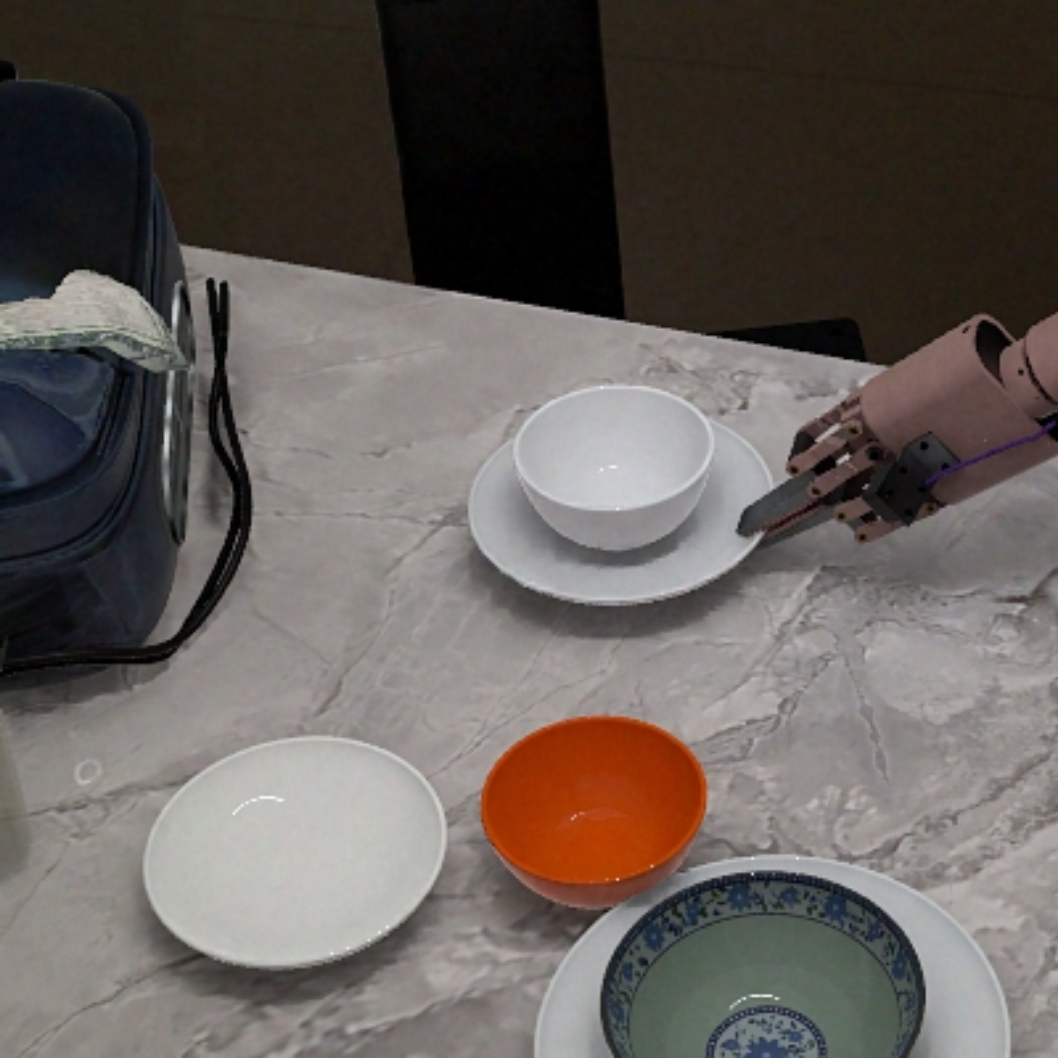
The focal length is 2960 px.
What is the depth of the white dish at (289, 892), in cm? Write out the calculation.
True span: about 15.3 cm
Edge pixels: (142, 851), (443, 851)
Apparent span = 443 - 142 = 301 px
Depth = focal length * true span / apparent span = 2960 * 15.3 / 301 = 150.5 cm
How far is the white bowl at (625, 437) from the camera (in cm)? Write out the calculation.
True span: about 11.2 cm
Edge pixels: (516, 466), (711, 466)
Apparent span = 711 - 516 = 195 px
Depth = focal length * true span / apparent span = 2960 * 11.2 / 195 = 170.0 cm
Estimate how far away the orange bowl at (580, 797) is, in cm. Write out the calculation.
True span: about 11.6 cm
Edge pixels: (498, 856), (695, 758)
Apparent span = sqrt((695 - 498)^2 + (856 - 758)^2) = 220 px
Depth = focal length * true span / apparent span = 2960 * 11.6 / 220 = 156.1 cm
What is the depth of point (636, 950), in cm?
142.7
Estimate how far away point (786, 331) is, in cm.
251.5
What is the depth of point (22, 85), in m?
1.751
